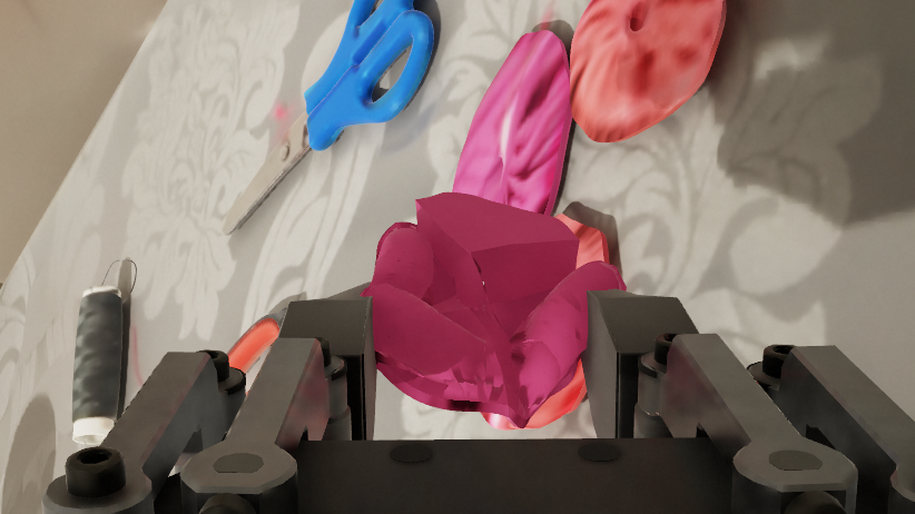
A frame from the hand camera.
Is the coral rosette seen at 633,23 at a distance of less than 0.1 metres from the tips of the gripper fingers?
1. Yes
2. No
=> 1.
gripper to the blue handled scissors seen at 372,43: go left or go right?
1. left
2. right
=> 1.
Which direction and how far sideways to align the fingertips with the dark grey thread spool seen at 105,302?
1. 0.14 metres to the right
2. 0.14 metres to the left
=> 2.
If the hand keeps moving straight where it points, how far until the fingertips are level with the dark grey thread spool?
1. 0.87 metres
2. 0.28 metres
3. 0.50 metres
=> 2.
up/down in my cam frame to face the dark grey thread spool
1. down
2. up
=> 1.
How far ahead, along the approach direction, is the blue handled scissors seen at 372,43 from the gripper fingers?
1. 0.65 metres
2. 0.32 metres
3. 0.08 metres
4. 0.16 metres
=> 4.
